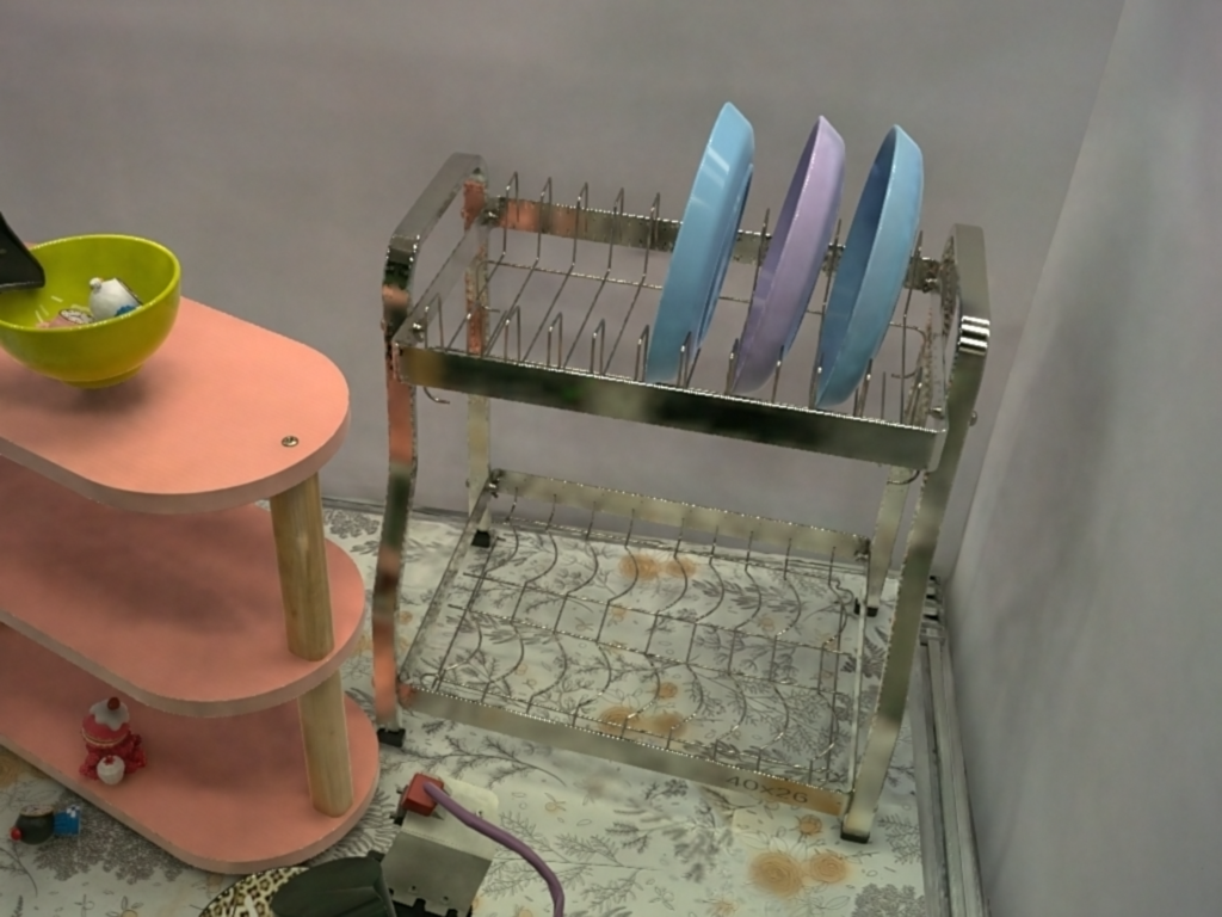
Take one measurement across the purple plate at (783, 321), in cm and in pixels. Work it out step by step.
Actual size ≈ 17.7 cm
Opposite edges: (750, 392), (836, 132)
Size in the image = sqrt((836 - 750)^2 + (392 - 132)^2) = 274 px
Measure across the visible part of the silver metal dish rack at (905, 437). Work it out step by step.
Actual size ≈ 40.1 cm
Opposite edges: (389, 459), (938, 537)
Size in the image = sqrt((938 - 389)^2 + (537 - 459)^2) = 555 px
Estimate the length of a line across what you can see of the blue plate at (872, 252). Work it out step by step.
Actual size ≈ 17.9 cm
Opposite edges: (831, 407), (911, 139)
Size in the image = sqrt((911 - 831)^2 + (407 - 139)^2) = 280 px
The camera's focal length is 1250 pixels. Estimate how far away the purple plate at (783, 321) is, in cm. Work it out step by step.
Depth = focal length * actual size / size in the image = 1250 * 17.7 / 274 = 80.7 cm
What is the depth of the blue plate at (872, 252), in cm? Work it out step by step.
Depth = focal length * actual size / size in the image = 1250 * 17.9 / 280 = 79.9 cm
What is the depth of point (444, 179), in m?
0.917
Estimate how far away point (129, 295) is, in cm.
74.8
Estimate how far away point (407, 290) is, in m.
0.845
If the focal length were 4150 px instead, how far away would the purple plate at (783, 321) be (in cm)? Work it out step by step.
Depth = focal length * actual size / size in the image = 4150 * 17.7 / 274 = 268.1 cm
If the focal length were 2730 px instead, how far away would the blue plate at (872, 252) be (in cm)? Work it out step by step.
Depth = focal length * actual size / size in the image = 2730 * 17.9 / 280 = 174.5 cm
